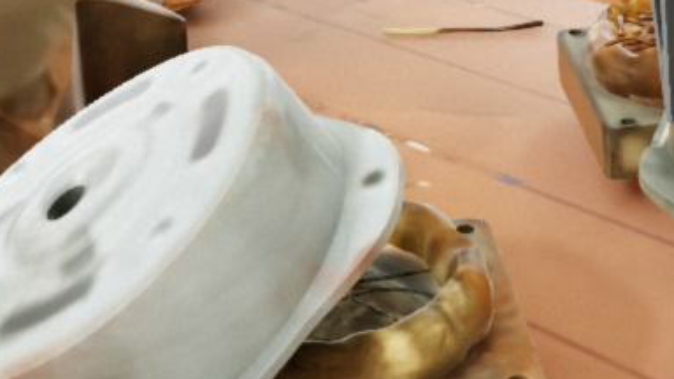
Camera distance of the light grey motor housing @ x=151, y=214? 0.201 metres.
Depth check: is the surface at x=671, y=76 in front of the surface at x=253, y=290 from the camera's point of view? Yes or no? No.
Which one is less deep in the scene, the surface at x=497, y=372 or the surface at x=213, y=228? The surface at x=213, y=228.
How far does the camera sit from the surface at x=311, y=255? 0.204 metres.
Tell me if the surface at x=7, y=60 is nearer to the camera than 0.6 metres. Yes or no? Yes.
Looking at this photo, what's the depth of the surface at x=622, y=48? 0.355 metres.
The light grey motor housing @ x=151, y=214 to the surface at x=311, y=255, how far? 0.027 metres.
